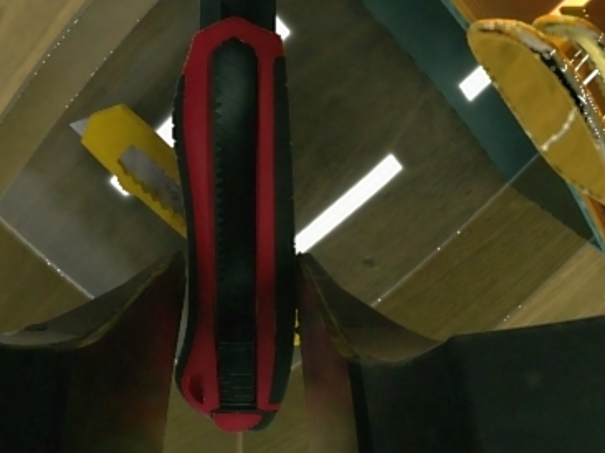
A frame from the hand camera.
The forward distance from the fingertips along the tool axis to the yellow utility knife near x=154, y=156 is 35 mm.
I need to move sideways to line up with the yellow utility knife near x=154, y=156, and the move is 32 mm left.
